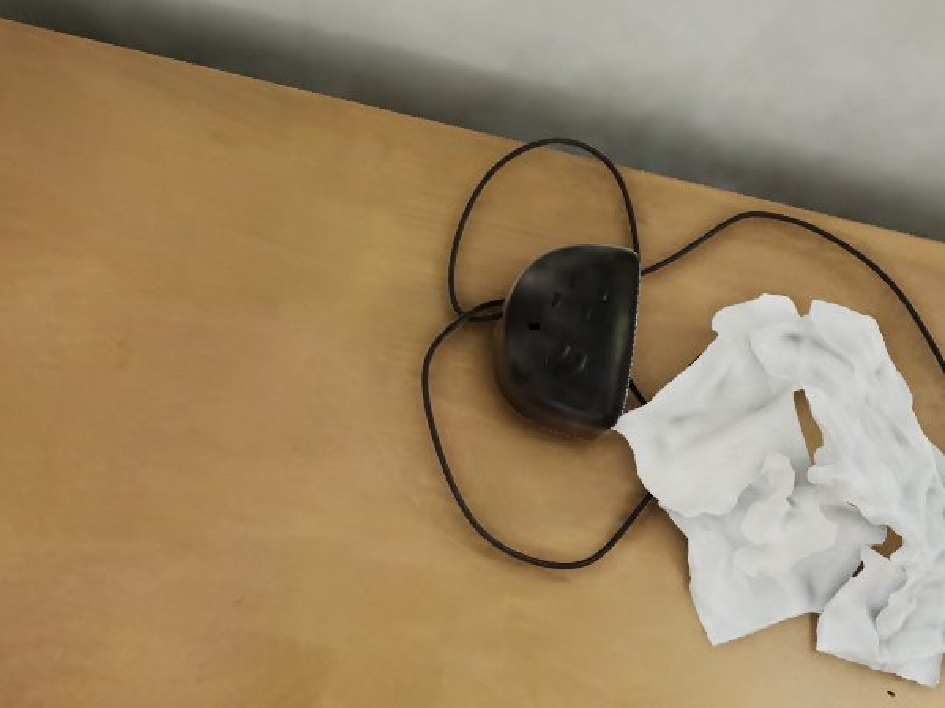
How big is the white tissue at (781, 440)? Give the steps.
Real size ≈ 20.0 cm
Endpoints: (722, 309), (885, 671)
Apparent size = √((885 − 722)² + (671 − 309)²) = 397 px
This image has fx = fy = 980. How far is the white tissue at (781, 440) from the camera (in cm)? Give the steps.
Depth = focal length × real size / apparent size = 980 × 20.0 / 397 = 49.4 cm
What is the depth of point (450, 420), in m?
0.51
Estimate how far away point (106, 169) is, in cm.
53.2
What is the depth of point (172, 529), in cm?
47.7
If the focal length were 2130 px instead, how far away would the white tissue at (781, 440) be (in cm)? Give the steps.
Depth = focal length × real size / apparent size = 2130 × 20.0 / 397 = 107.3 cm
